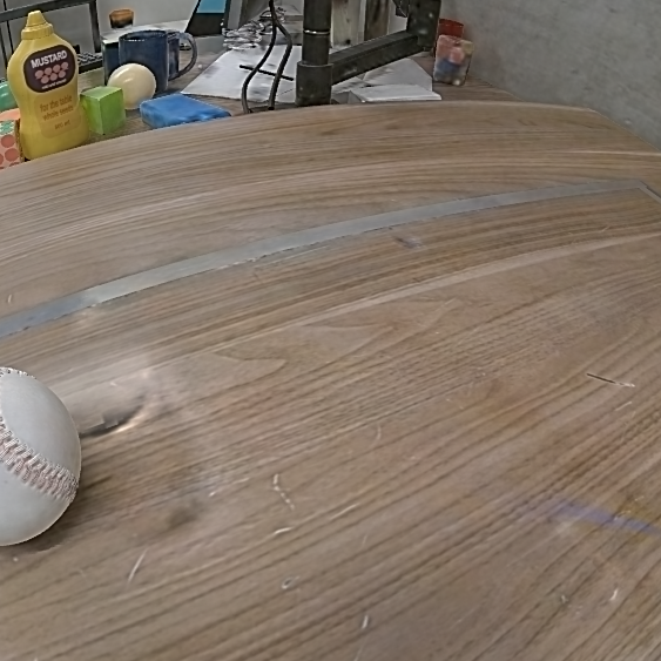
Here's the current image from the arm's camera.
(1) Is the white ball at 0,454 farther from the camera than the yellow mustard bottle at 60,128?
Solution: No
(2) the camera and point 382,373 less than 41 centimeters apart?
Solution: Yes
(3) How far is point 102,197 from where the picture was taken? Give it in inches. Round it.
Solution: It's roughly 16 inches from the lens.
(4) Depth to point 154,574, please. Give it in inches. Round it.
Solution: The depth is 8 inches.
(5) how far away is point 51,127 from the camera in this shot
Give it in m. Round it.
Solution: Close to 0.57 meters.
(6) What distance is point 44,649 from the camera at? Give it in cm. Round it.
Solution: The camera is 16 centimeters from point 44,649.
